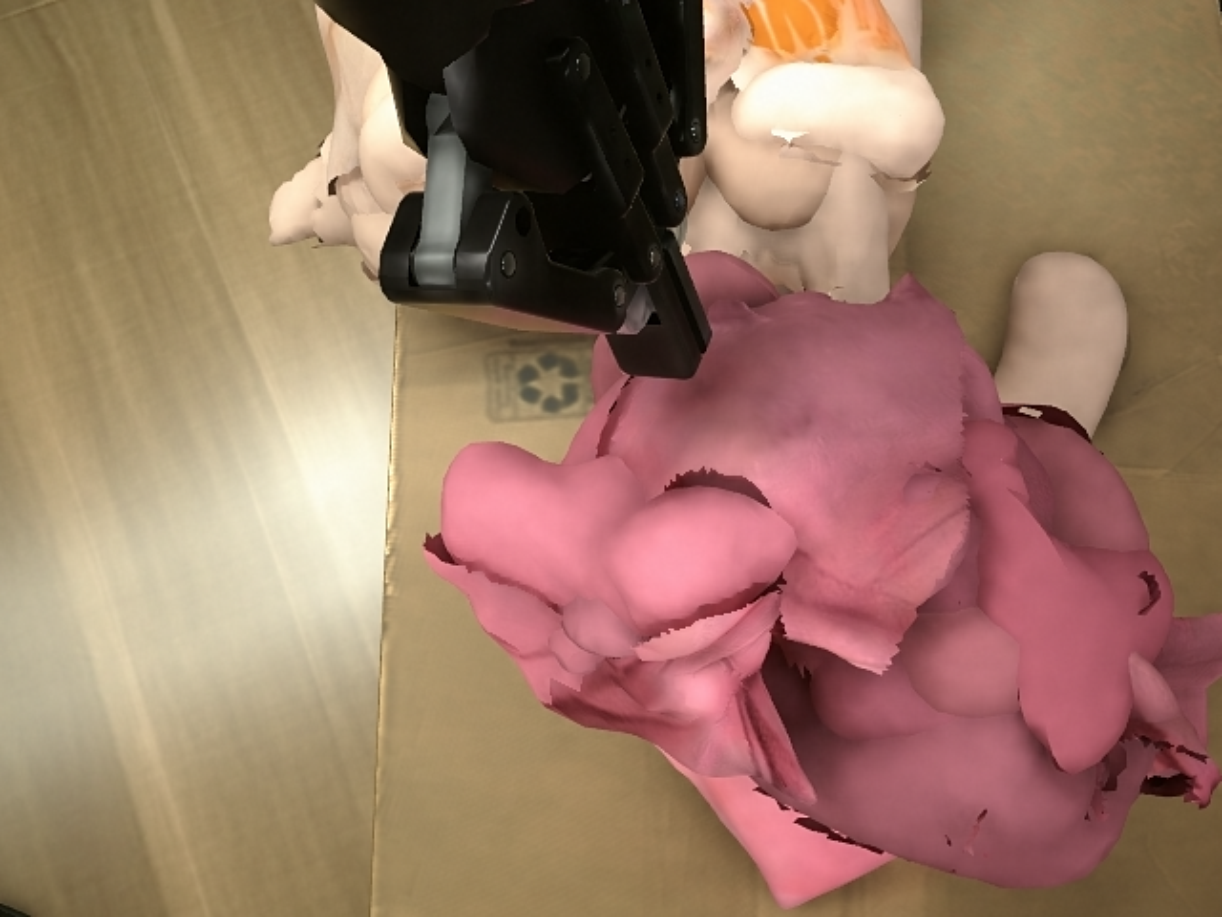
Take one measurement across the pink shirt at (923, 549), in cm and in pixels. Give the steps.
True size ≈ 14.7 cm
Edges: (674, 766), (1074, 419)
Apparent size = √((1074 − 674)² + (766 − 419)²) = 530 px
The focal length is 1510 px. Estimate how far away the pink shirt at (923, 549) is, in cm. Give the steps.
Depth = focal length × true size / apparent size = 1510 × 14.7 / 530 = 41.9 cm
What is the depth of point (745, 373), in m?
0.390
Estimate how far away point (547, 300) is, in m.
0.306
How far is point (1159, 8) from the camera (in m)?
0.614
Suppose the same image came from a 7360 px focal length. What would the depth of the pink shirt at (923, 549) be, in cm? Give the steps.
Depth = focal length × true size / apparent size = 7360 × 14.7 / 530 = 204.1 cm
